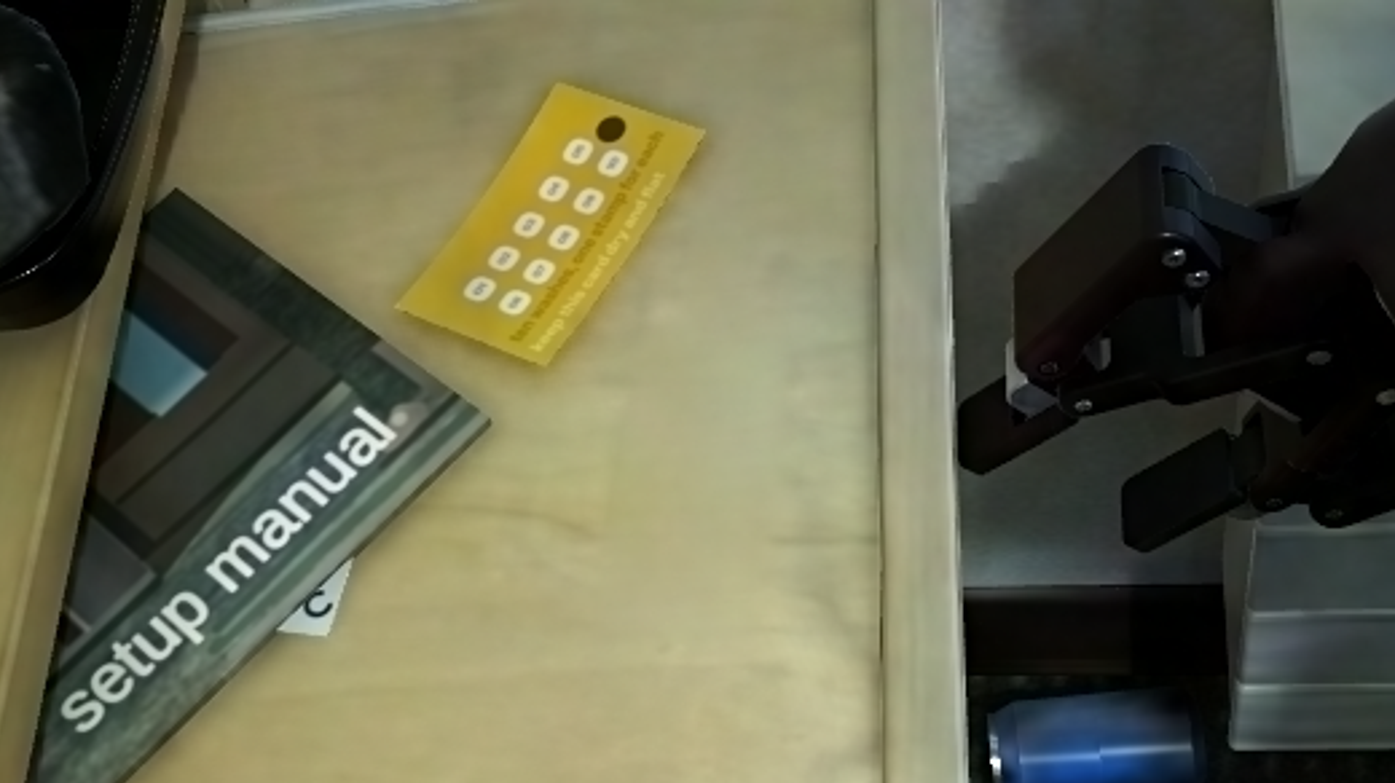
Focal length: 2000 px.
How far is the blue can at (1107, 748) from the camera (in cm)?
113.2
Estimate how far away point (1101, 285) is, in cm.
44.7
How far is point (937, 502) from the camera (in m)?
0.506
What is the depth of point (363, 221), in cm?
59.0
